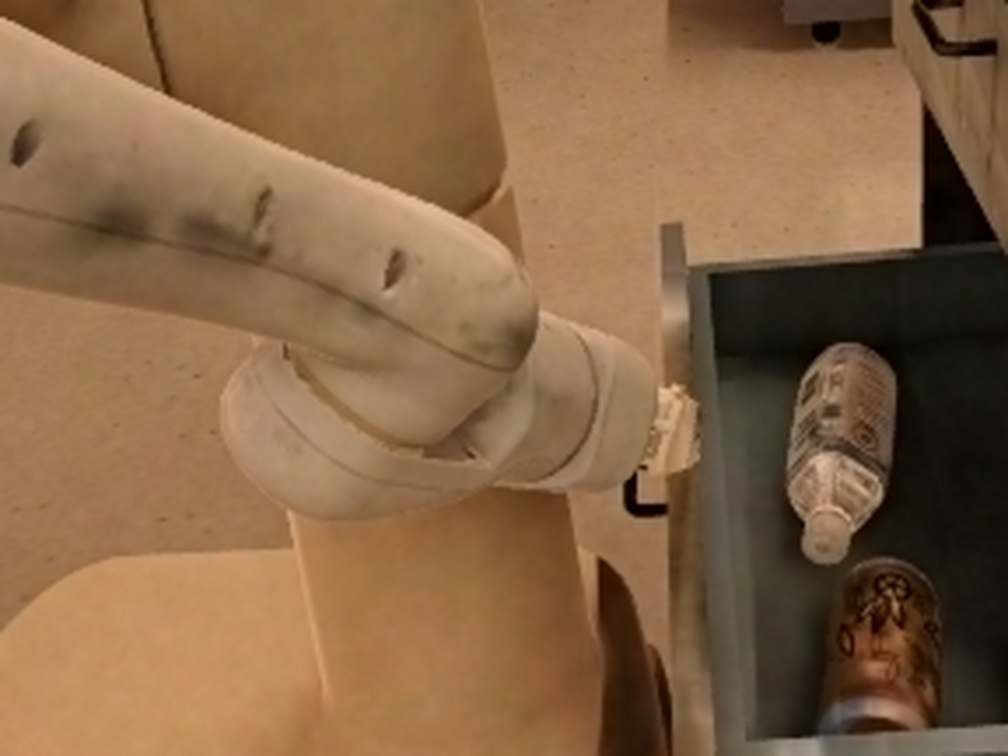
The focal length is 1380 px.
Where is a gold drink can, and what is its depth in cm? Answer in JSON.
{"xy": [890, 642], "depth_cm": 73.5}
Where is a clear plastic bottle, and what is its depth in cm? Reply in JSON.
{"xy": [845, 411], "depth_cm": 92.5}
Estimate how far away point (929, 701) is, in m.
0.71
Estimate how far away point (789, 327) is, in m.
1.11
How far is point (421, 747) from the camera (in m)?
0.83
